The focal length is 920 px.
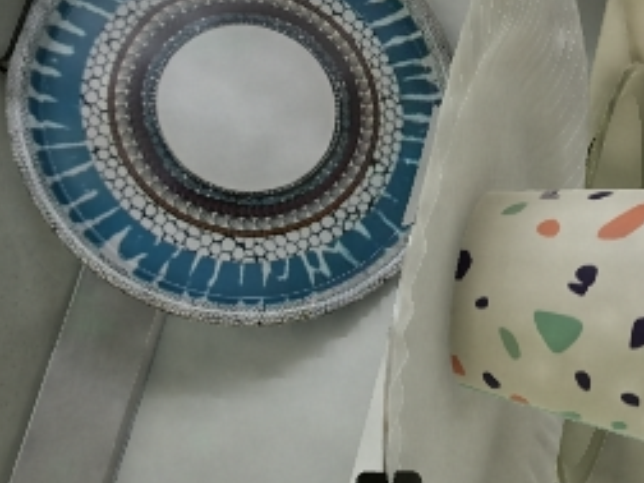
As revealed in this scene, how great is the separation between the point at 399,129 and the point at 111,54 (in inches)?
11.20

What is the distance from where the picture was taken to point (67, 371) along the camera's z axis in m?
0.980

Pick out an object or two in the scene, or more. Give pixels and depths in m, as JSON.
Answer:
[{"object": "blue patterned decorative plate", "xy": [139, 88], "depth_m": 0.912}]

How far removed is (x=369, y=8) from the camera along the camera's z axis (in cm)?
96.3

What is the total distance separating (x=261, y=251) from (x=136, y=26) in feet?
0.814

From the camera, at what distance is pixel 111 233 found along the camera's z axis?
34.60 inches

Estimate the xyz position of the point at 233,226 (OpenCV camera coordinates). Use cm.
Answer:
(-8.2, -1.4, 89.1)

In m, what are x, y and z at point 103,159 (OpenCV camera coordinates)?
(-0.201, -0.075, 0.893)

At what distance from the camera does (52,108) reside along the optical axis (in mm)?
900

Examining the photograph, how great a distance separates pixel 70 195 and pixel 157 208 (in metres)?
0.078

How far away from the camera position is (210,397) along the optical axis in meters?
0.927

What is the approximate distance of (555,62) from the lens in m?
0.290

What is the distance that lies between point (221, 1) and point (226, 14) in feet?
0.046

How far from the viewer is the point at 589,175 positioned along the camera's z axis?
0.512m

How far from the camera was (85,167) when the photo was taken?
35.04 inches
